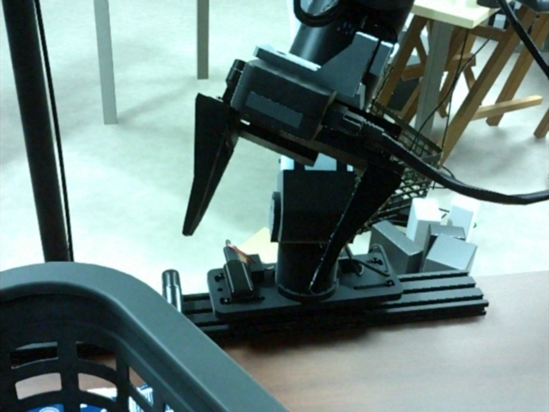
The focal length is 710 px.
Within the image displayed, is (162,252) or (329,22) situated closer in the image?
(329,22)

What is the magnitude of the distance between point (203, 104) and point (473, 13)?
4.788 ft

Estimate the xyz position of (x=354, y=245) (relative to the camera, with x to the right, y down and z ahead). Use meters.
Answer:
(0.240, 0.119, 2.114)

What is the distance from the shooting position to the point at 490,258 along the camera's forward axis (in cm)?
210.0

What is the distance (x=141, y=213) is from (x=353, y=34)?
1853 mm

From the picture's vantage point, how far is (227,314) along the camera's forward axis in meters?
0.699

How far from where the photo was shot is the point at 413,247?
182.3cm

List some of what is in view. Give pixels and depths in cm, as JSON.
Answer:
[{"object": "grey plastic basket", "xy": [104, 314], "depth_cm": 37.7}]

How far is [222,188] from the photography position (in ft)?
7.653

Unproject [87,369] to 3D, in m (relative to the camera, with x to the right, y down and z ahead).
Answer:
(-0.105, 0.092, 0.397)

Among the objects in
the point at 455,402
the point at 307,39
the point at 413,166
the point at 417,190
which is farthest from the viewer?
the point at 417,190

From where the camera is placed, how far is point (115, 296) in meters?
0.366

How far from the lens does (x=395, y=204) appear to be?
84.61 inches

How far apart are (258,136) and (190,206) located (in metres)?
0.066

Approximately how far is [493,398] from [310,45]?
44.4 cm

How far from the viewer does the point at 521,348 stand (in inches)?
29.42

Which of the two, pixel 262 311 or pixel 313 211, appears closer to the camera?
pixel 313 211

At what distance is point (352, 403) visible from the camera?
2.204 feet
